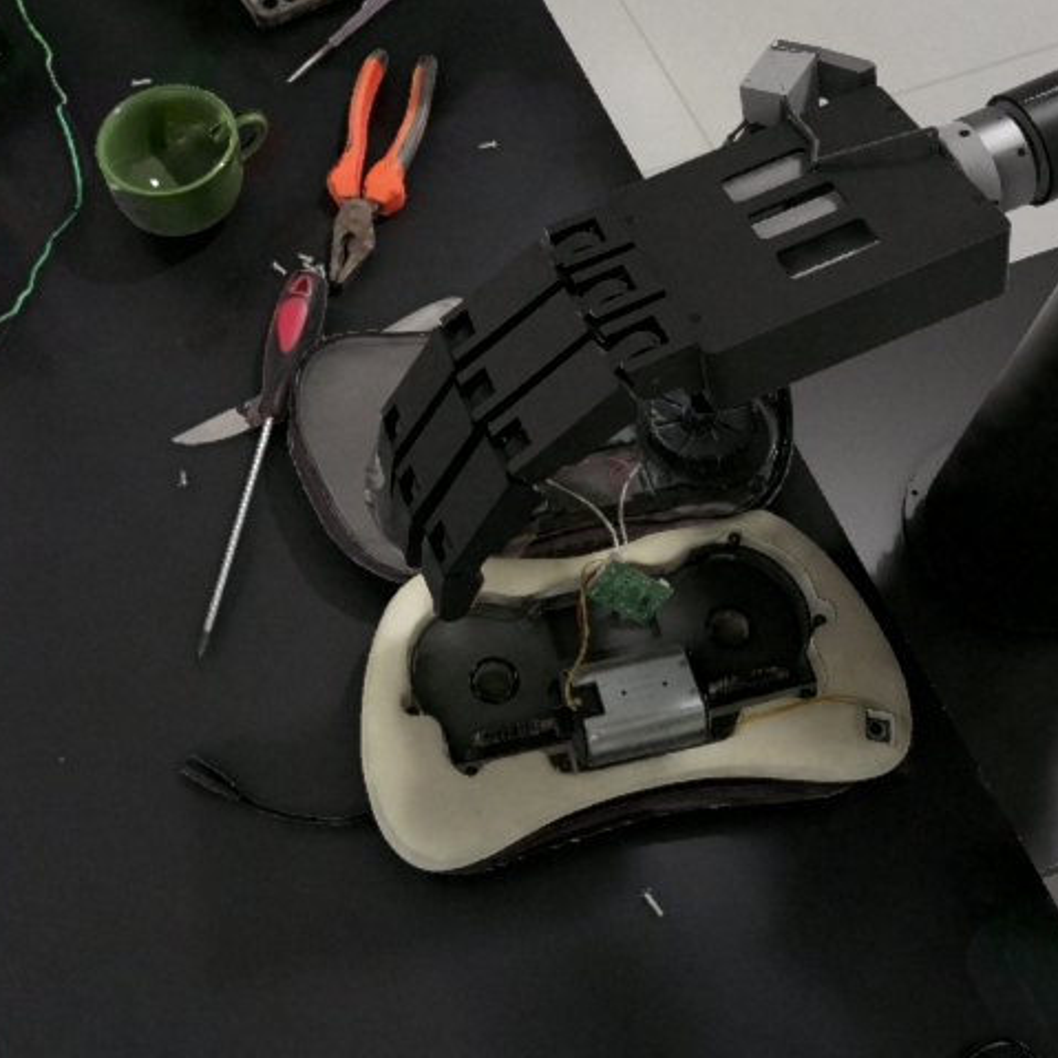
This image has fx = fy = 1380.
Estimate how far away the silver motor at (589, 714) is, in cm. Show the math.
True span ~ 17.5 cm
Endpoints: (473, 740), (785, 671)
Apparent span = sqrt((785 - 473)**2 + (740 - 671)**2) = 320 px
Depth = focal length * true span / apparent span = 1380 * 17.5 / 320 = 75.5 cm
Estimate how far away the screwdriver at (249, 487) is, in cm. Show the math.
True span ~ 25.9 cm
Endpoints: (202, 653), (312, 269)
Apparent span = sqrt((312 - 202)**2 + (653 - 269)**2) = 399 px
Depth = focal length * true span / apparent span = 1380 * 25.9 / 399 = 89.6 cm
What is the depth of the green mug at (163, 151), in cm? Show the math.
True span ~ 10.1 cm
Endpoints: (104, 123), (240, 188)
Apparent span = sqrt((240 - 104)**2 + (188 - 123)**2) = 151 px
Depth = focal length * true span / apparent span = 1380 * 10.1 / 151 = 92.3 cm
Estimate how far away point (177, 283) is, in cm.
95.0
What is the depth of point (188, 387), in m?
0.907
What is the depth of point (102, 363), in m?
0.918
